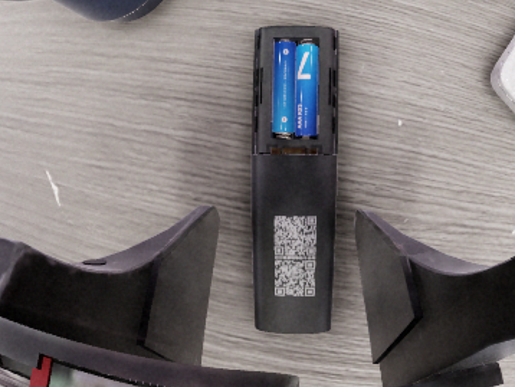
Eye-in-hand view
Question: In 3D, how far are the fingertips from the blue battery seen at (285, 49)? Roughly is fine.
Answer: About 3 inches

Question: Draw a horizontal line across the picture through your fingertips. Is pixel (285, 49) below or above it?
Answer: Above

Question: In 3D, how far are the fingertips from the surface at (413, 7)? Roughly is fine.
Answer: About 5 inches

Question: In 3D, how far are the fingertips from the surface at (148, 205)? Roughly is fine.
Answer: About 3 inches

